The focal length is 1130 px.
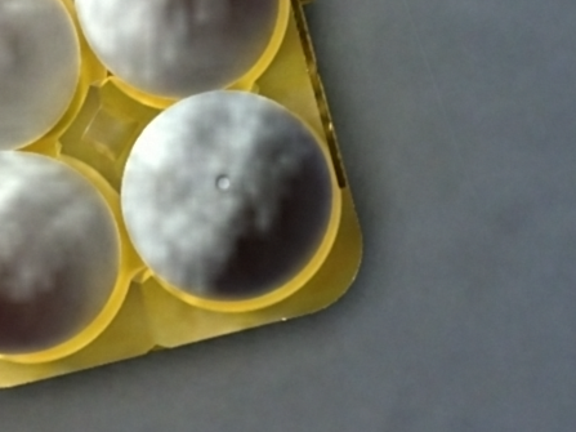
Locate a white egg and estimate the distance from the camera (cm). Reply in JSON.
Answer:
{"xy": [204, 1], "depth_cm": 20.9}

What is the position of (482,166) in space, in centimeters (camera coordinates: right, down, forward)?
(4.2, -1.1, 25.1)

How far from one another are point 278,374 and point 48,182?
7.1 cm

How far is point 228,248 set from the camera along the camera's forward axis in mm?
199

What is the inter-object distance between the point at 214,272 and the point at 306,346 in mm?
54

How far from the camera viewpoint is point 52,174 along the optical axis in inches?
8.60

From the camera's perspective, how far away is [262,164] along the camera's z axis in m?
0.197

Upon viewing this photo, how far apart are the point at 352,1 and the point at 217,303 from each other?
0.077 m

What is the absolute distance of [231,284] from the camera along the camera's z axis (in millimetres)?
208

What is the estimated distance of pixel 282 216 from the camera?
201 millimetres

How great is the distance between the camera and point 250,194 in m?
0.196

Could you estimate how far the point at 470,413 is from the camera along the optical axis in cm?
24.5

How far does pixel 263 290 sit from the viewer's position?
21.6cm

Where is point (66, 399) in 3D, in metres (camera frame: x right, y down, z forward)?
(-0.051, 0.042, 0.258)
